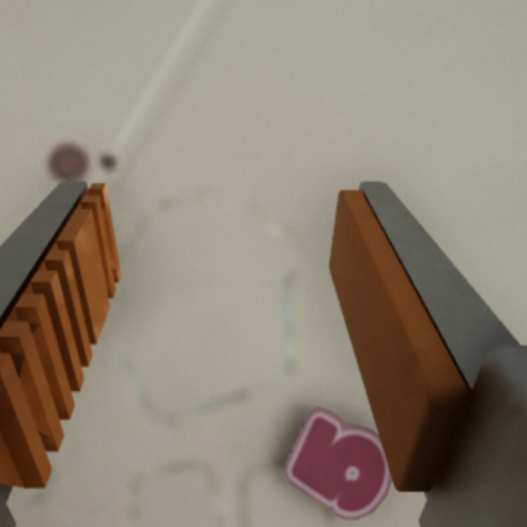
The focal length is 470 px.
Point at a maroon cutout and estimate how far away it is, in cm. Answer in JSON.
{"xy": [334, 477], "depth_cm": 10.6}
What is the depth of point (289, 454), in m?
0.106
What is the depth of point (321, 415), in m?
0.106
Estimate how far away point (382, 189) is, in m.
0.066
